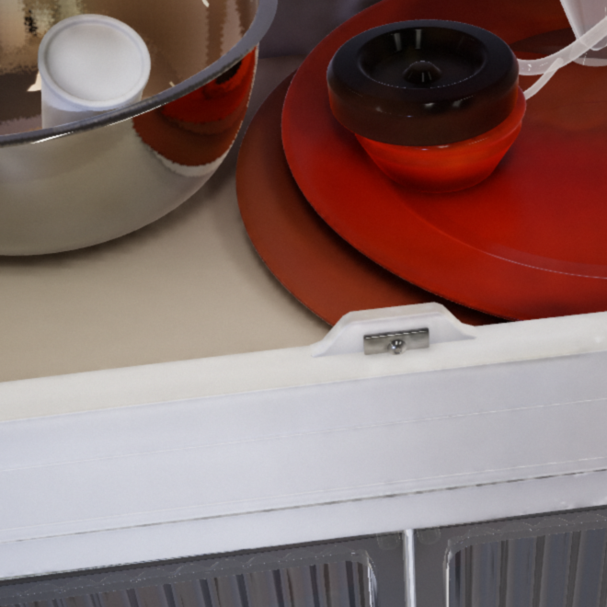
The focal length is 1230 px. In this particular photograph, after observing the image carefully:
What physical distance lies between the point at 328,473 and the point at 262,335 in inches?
2.90

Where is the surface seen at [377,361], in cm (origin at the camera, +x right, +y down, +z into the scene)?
(2.0, 1.6, 33.9)

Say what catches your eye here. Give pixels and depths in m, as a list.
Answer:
- small red pot (466, 160): 0.447 m
- black disc (467, 96): 0.432 m

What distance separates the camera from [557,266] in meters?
0.42

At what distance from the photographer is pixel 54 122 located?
0.41 metres

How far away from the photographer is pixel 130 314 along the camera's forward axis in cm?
42.8

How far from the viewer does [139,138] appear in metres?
0.41

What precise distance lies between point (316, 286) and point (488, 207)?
0.08m

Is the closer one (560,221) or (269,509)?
(269,509)

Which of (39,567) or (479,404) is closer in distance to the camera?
(479,404)

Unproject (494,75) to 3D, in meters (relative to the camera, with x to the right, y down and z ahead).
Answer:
(0.069, -0.082, 0.442)

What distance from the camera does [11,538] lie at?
359 millimetres

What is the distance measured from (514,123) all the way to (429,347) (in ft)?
0.46

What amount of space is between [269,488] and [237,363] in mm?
40

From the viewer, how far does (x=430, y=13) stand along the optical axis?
1.793 feet

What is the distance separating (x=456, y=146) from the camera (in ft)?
1.45

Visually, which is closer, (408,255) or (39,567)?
(39,567)

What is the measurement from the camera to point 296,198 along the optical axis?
1.515 ft
